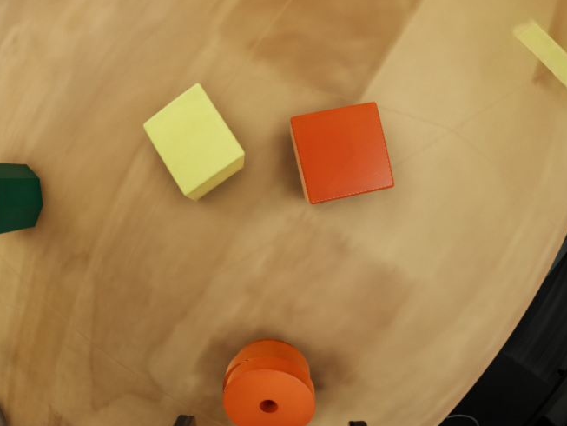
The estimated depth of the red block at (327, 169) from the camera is 0.11 metres.
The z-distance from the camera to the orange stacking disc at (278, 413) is 0.11 metres.
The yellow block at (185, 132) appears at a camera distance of 0.11 metres.
